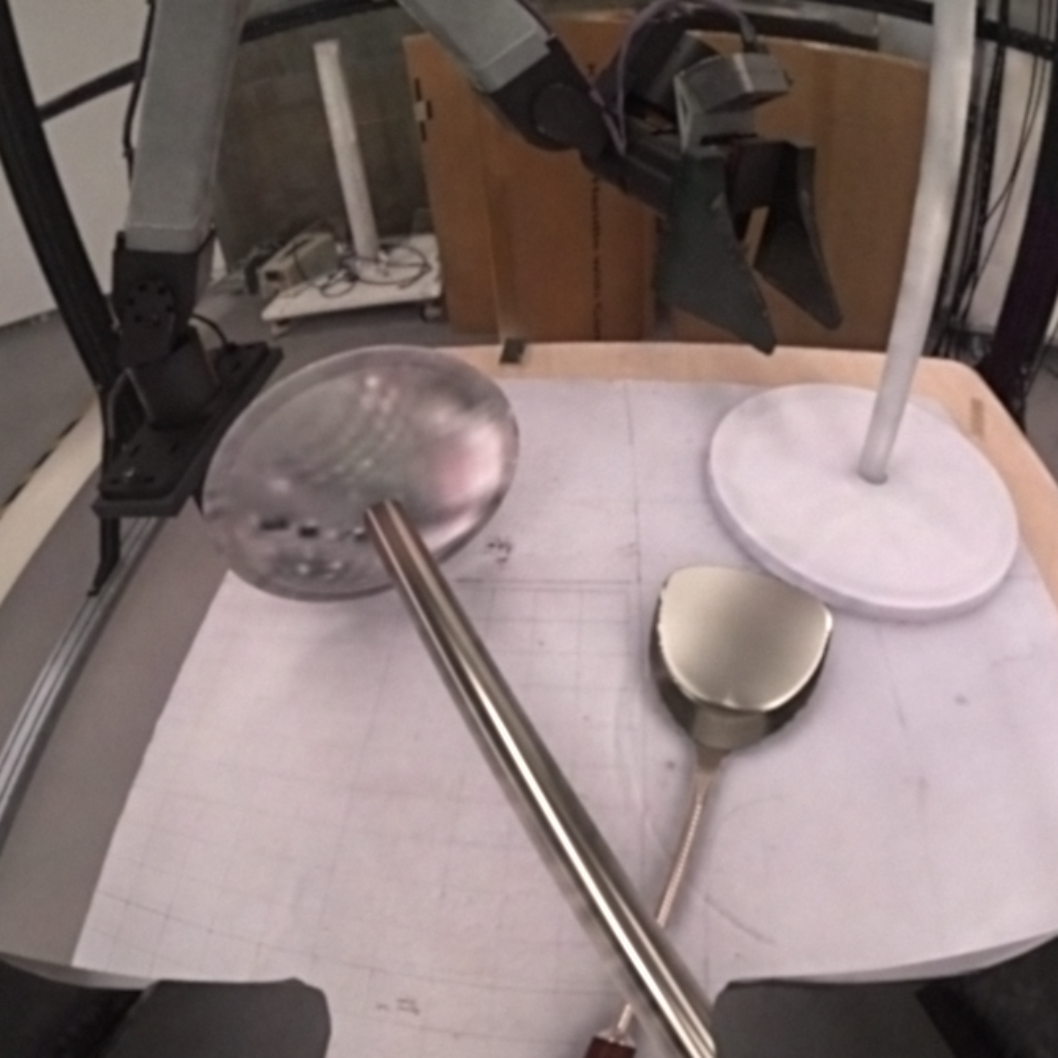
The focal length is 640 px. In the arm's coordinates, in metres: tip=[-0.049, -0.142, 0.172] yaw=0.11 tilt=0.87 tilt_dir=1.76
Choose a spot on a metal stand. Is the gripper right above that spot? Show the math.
Metal stand: pixel (436, 439)
Going straight down, the gripper lands at: (552, 1021)
Gap right in the picture ≈ -0.036 m
Gap up in the picture ≈ 0.208 m
Picture right, in the arm's axes = (cos(yaw), sin(yaw)) = (cos(0.11), sin(0.11)) = (0.994, 0.110)
Picture up, in the arm's axes = (-sin(yaw), cos(yaw)) = (-0.110, 0.994)
Move = gap right * picture right + gap up * picture up = -0.036 * (0.994, 0.110) + 0.208 * (-0.110, 0.994) = (-0.059, 0.203) m
Target = tip + move = (-0.049, -0.142) + (-0.059, 0.203) = (-0.108, 0.061) m
Length of the move = sqrt((-0.059)^2 + 0.203^2) = 0.211 m
Lined up (within 0.02 m)? 0.211 >= 0.02, so no
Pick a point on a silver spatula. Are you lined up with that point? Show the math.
Silver spatula: pixel (771, 632)
Going straight down, the gripper lands at: (552, 1021)
Gap right in the picture ≈ 0.107 m
Gap up in the picture ≈ 0.154 m
Picture right, in the arm's axes = (cos(yaw), sin(yaw)) = (cos(0.11), sin(0.11)) = (0.994, 0.110)
Picture up, in the arm's axes = (-sin(yaw), cos(yaw)) = (-0.110, 0.994)
Move = gap right * picture right + gap up * picture up = 0.107 * (0.994, 0.110) + 0.154 * (-0.110, 0.994) = (0.089, 0.165) m
Target = tip + move = (-0.049, -0.142) + (0.089, 0.165) = (0.040, 0.023) m
Length of the move = sqrt(0.089^2 + 0.165^2) = 0.187 m
Lined up (within 0.02 m)? 0.187 >= 0.02, so no
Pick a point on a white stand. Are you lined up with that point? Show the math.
White stand: pixel (796, 474)
Going straight down, the gripper lands at: (552, 1021)
Gap right in the picture ≈ 0.160 m
Gap up in the picture ≈ 0.273 m
Picture right, in the arm's axes = (cos(yaw), sin(yaw)) = (cos(0.11), sin(0.11)) = (0.994, 0.110)
Picture up, in the arm's axes = (-sin(yaw), cos(yaw)) = (-0.110, 0.994)
Move = gap right * picture right + gap up * picture up = 0.160 * (0.994, 0.110) + 0.273 * (-0.110, 0.994) = (0.129, 0.289) m
Target = tip + move = (-0.049, -0.142) + (0.129, 0.289) = (0.080, 0.147) m
Length of the move = sqrt(0.129^2 + 0.289^2) = 0.316 m
Lined up (within 0.02 m)? 0.316 >= 0.02, so no
